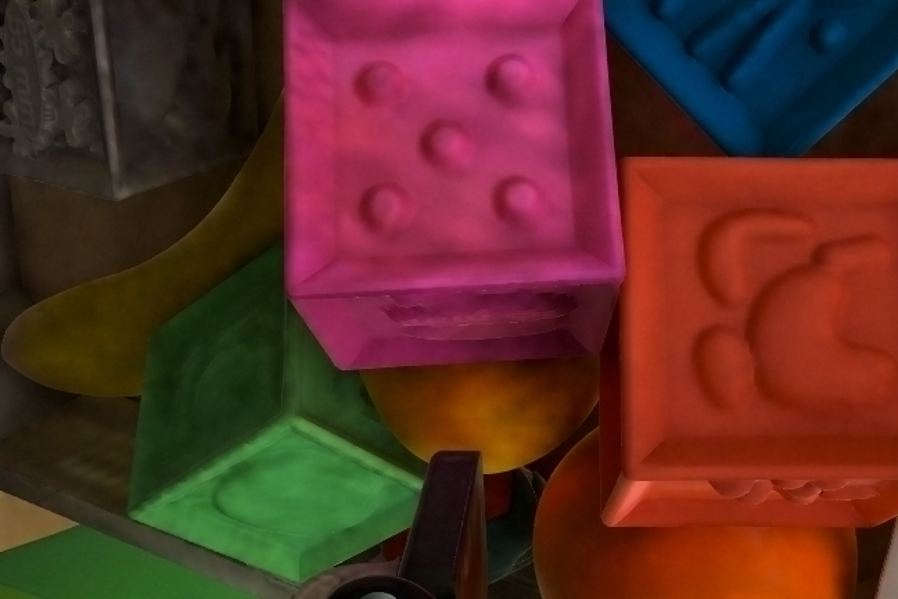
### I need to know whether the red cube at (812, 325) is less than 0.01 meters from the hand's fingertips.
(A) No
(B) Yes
A

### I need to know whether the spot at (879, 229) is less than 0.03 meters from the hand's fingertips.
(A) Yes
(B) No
B

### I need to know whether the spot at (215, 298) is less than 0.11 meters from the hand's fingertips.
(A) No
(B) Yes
A

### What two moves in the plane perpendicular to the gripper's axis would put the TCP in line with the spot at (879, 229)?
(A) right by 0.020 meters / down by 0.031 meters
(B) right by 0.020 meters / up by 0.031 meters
B

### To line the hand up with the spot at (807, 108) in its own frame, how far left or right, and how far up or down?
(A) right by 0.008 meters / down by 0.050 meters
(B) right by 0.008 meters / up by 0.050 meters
B

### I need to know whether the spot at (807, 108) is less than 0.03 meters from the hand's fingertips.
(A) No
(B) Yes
A

